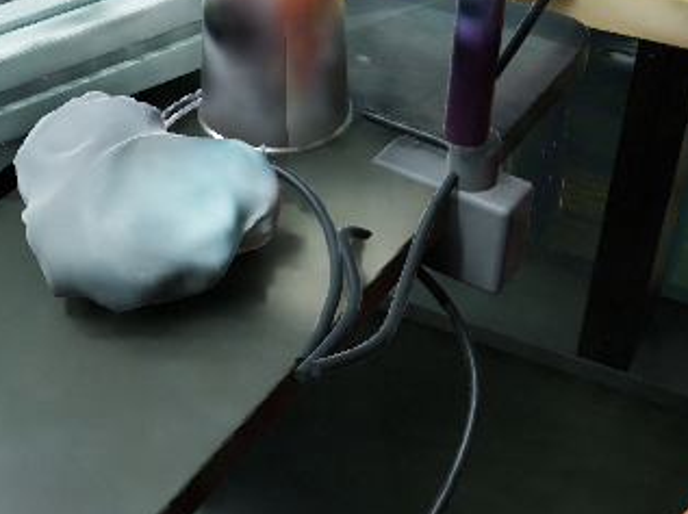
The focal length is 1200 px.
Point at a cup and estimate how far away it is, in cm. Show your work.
Location: (246, 18)
Edge pixels: (201, 22), (344, 22)
Apparent size = 344 - 201 = 143 px
Physical size ≈ 5.7 cm
Depth = focal length × physical size / apparent size = 1200 × 5.7 / 143 = 47.8 cm
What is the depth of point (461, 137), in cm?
44.4
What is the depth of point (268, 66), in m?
0.468
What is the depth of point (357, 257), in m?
0.438
